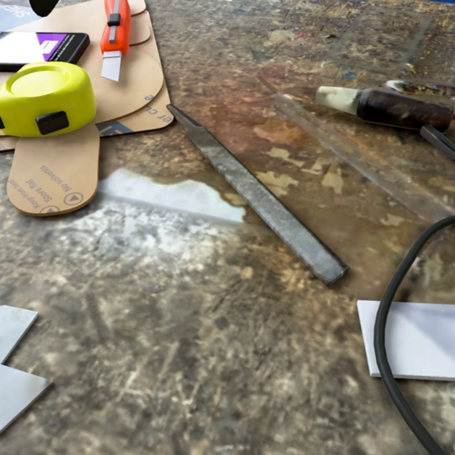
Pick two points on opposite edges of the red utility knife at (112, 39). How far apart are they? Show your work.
Actual size ≈ 2.9 cm
Opposite edges: (101, 39), (128, 41)
Size in the image = √((128 − 101)² + (41 − 39)²) = 27 px
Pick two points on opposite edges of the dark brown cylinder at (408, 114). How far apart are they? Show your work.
Actual size ≈ 8.0 cm
Opposite edges: (361, 93), (446, 132)
Size in the image = √((446 − 361)² + (132 − 93)²) = 94 px
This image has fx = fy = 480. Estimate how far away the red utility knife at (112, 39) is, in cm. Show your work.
Distance = focal length × actual size / size in the image = 480 × 2.9 / 27 = 51.6 cm
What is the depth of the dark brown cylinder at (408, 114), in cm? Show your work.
Distance = focal length × actual size / size in the image = 480 × 8.0 / 94 = 40.9 cm
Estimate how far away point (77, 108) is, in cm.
42.0
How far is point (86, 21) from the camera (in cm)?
60.7
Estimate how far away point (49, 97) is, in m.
0.404
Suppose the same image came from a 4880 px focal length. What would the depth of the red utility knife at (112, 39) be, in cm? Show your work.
Distance = focal length × actual size / size in the image = 4880 × 2.9 / 27 = 524.1 cm
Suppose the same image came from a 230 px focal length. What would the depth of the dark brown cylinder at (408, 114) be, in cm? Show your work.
Distance = focal length × actual size / size in the image = 230 × 8.0 / 94 = 19.6 cm
